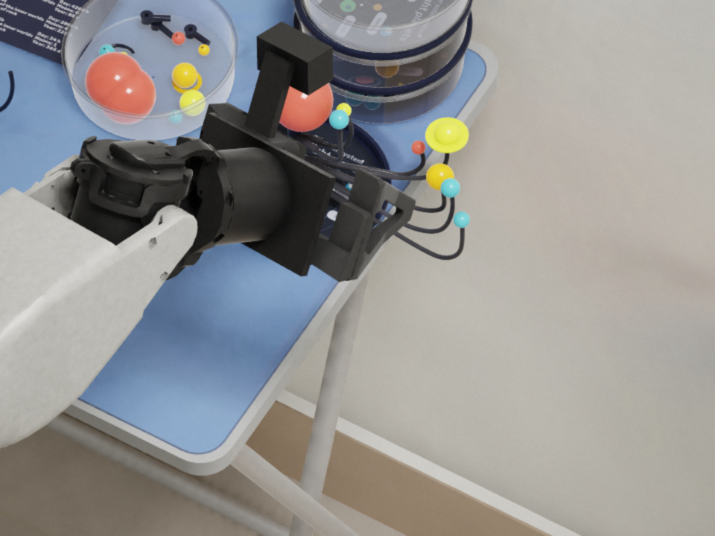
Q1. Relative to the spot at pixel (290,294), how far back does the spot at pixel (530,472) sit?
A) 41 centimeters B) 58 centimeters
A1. B)

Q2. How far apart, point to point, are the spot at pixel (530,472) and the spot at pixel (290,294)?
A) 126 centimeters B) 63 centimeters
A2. B)

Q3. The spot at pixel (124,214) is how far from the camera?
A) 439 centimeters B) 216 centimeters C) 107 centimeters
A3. B)

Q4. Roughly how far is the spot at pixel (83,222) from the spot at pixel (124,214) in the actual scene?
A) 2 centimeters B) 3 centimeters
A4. B)

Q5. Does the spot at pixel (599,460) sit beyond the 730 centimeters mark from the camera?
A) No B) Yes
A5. A)

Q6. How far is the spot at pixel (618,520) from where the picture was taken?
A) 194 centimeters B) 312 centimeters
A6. B)

